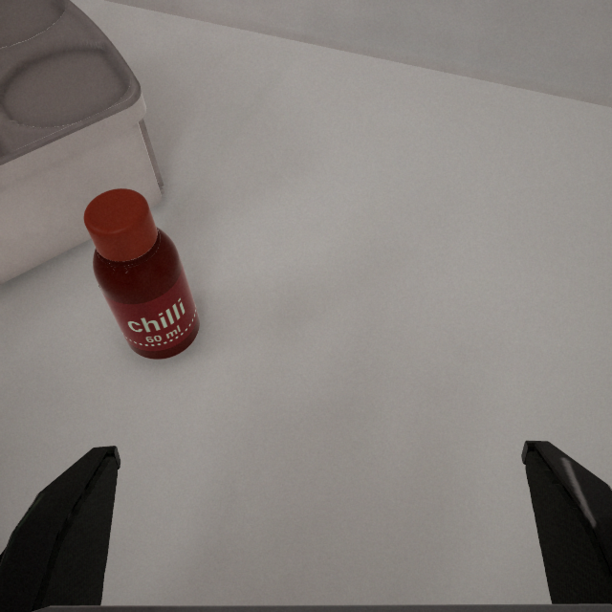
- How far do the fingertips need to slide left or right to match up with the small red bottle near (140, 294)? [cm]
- left by 8.5 centimetres
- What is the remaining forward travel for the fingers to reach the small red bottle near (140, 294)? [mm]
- 172 millimetres
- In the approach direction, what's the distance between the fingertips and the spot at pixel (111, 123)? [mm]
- 278 millimetres
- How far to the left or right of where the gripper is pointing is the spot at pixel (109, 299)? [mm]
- left by 103 millimetres
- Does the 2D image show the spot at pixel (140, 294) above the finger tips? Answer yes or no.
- yes
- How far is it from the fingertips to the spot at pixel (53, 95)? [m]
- 0.342 metres
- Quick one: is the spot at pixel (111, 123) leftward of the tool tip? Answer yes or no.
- yes
